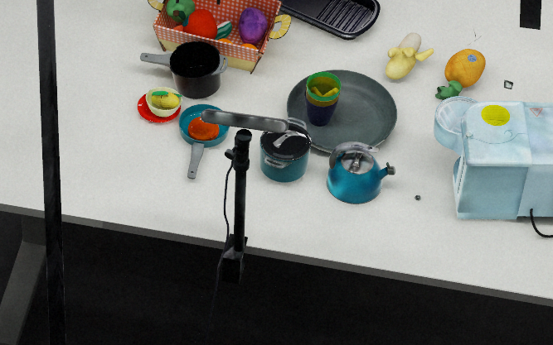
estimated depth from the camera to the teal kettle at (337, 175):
4.3 m
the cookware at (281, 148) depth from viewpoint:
4.3 m
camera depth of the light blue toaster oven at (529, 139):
4.2 m
